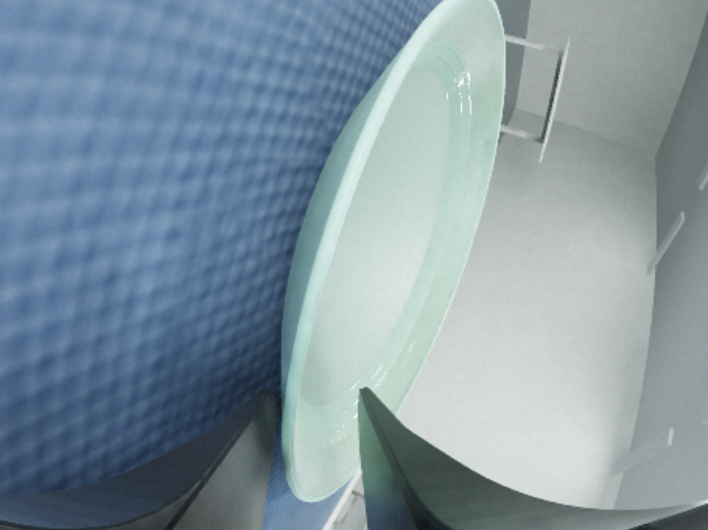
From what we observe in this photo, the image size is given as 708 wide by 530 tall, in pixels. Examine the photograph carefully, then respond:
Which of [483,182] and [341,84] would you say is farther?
[483,182]

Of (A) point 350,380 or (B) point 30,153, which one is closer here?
(B) point 30,153

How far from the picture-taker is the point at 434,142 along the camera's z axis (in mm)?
185

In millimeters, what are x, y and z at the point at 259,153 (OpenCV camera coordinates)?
(-19, -23, 86)

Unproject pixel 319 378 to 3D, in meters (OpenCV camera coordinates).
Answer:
(-0.012, 0.041, 0.153)

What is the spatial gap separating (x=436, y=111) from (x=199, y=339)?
134 mm

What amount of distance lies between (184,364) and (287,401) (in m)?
0.02

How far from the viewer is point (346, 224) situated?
0.13 meters

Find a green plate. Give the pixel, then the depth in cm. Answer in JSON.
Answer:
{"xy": [372, 204], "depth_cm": 14.2}

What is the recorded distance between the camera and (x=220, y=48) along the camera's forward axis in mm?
66

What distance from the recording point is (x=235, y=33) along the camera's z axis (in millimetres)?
67

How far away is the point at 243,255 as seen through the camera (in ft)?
0.31

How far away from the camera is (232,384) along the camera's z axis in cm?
10.7

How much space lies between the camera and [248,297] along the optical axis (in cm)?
10.1

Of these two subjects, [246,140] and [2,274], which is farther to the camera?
[246,140]

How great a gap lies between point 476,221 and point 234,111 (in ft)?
0.66

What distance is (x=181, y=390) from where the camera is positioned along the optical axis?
3.43 inches

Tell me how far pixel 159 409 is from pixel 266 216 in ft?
0.16
